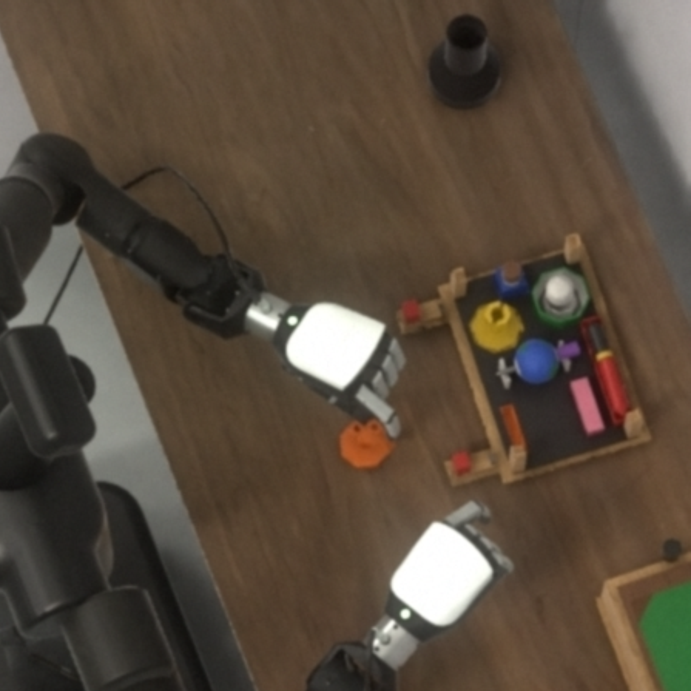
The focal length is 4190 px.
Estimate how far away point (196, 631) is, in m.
5.307
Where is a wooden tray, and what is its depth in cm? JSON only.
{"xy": [628, 648], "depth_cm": 444.4}
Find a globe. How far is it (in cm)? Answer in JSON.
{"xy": [532, 352], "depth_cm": 453.5}
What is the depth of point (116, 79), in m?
4.718
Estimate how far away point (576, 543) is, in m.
4.538
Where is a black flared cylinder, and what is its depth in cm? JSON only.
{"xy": [457, 84], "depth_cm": 464.2}
